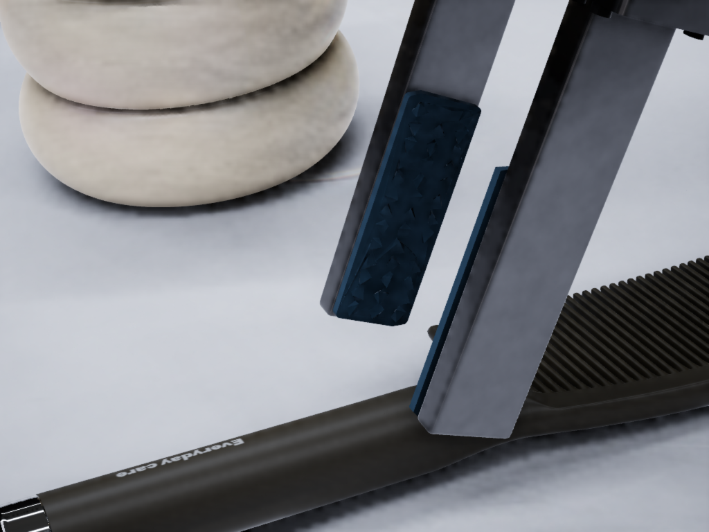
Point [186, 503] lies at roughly 12.3 inches from the camera.
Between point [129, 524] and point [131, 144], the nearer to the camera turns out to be point [129, 524].
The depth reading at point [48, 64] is 17.2 inches.
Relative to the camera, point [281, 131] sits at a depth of 17.5 inches.
